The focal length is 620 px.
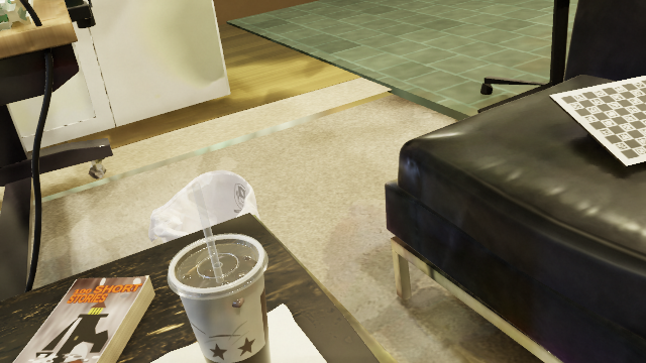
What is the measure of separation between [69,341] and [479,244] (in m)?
0.656

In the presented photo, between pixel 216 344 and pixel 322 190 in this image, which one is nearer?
pixel 216 344

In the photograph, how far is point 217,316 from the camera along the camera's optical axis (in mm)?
557

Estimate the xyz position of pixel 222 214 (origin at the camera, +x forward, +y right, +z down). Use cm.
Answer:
(134.7, -22.0, 7.2)

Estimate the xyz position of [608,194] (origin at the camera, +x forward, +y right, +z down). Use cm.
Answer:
(93.3, 43.2, 1.9)

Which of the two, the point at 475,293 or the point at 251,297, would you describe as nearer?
the point at 251,297

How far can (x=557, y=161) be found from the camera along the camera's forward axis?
1035 millimetres

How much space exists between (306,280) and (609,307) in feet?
1.354

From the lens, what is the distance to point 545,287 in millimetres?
926

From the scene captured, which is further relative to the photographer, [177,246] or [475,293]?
[475,293]

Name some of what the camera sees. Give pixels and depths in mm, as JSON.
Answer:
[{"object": "black cord", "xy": [37, 203], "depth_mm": 885}, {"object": "drinking straw", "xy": [203, 211], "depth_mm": 543}]

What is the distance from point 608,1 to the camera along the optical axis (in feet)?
4.290

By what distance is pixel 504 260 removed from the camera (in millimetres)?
996

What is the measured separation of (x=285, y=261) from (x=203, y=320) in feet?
0.933

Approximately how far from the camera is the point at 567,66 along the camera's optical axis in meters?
1.426

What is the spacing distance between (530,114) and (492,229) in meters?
0.331

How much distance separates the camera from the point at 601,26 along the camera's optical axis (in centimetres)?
133.0

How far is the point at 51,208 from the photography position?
6.572 feet
